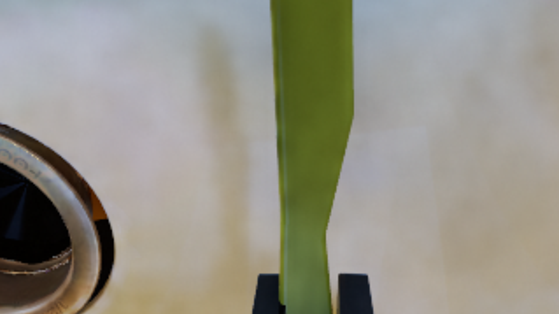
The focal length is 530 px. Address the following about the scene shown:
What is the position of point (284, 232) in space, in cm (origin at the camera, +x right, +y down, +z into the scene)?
(0.1, 1.5, 10.3)

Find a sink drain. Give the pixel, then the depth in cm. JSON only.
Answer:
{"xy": [25, 258], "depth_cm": 29.9}

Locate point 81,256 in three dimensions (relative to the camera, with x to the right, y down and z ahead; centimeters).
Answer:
(-9.2, 4.7, 25.2)

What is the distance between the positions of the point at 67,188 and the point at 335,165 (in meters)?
0.172

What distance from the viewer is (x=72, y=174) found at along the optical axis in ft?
0.877

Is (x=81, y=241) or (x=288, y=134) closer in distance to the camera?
(x=288, y=134)

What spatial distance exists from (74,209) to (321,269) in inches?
6.47

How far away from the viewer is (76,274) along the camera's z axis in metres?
0.257

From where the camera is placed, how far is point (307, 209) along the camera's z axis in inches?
4.01

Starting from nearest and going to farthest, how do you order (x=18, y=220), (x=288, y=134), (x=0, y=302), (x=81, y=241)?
(x=288, y=134)
(x=81, y=241)
(x=0, y=302)
(x=18, y=220)

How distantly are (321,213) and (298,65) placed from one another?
0.099ft

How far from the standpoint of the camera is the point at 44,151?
10.26 inches

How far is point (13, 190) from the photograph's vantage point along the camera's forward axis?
0.993 ft

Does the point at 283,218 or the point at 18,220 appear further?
the point at 18,220

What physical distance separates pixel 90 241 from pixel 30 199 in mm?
77

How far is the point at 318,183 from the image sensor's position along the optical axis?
100mm

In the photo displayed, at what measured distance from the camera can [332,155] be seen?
98 millimetres

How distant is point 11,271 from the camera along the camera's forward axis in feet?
0.962
